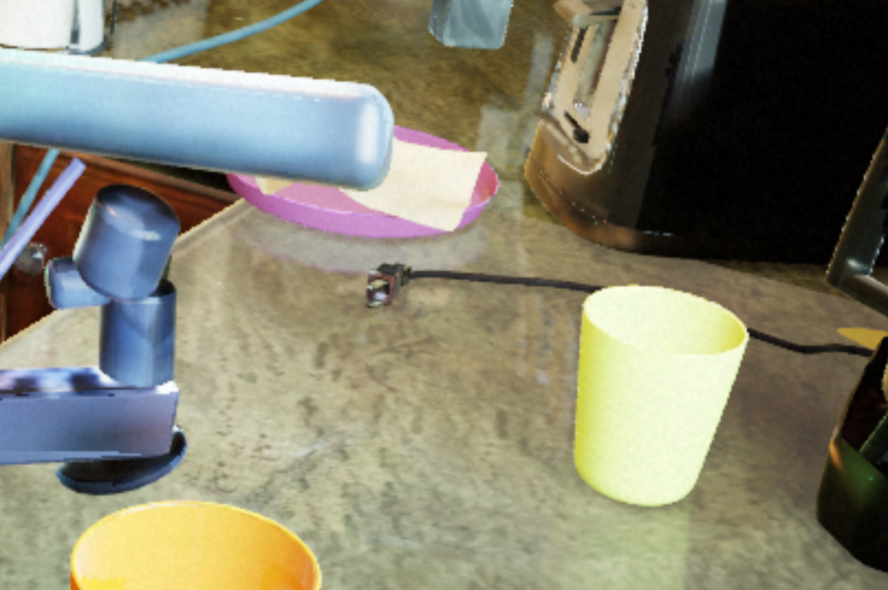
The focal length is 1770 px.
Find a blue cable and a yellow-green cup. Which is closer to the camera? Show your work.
Blue cable: pixel (195, 45), depth ≈ 135.4 cm
Yellow-green cup: pixel (637, 430), depth ≈ 79.4 cm
Comparison: 79.4 < 135.4
Answer: yellow-green cup
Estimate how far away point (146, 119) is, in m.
0.58
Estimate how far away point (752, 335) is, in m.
1.02
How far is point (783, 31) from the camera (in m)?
1.07
